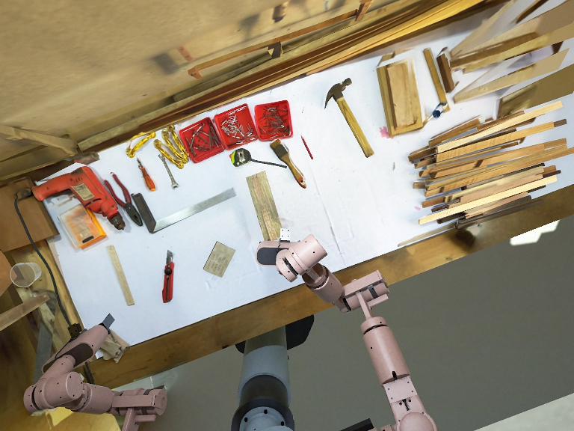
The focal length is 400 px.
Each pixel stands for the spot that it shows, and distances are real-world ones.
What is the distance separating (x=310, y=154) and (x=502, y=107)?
2.070 feet

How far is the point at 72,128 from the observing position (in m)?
1.202

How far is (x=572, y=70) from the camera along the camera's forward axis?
126.8cm

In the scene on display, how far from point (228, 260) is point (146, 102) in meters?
0.554

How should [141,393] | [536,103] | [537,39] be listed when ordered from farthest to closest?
[536,103]
[537,39]
[141,393]

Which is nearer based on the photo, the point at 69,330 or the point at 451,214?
the point at 69,330

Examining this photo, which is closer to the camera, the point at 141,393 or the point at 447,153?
the point at 141,393

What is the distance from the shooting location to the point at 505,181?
4.298ft

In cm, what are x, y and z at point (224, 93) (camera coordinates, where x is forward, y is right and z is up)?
(124.9, -19.6, 38.1)

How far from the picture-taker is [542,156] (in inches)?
51.47

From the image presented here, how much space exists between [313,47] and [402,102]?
0.326 metres

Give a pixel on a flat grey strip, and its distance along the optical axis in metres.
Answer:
(158, 225), 1.305 metres

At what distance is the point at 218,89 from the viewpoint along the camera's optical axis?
124.3 centimetres

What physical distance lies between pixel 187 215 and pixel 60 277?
1.500ft

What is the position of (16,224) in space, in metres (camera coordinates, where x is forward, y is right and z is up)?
(1.247, -0.846, -0.027)

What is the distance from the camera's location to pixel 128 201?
50.46 inches

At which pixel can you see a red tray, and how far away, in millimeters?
(206, 127), 1270 millimeters

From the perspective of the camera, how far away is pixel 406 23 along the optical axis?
4.088 feet

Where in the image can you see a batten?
(534,172)

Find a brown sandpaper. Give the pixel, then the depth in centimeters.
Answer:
(221, 252), 131.2 centimeters

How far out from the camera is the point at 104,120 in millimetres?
1207
